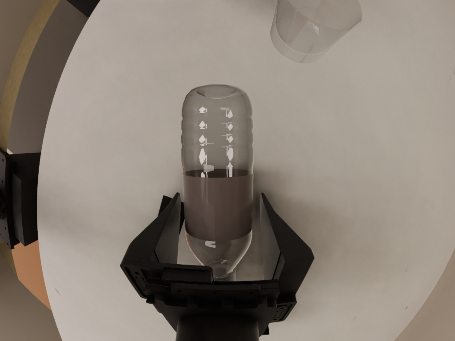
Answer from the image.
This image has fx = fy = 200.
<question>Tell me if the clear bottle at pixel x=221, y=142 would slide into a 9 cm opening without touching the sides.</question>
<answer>yes</answer>
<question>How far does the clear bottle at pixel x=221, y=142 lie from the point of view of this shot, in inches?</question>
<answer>Estimated at 5.1 in.</answer>
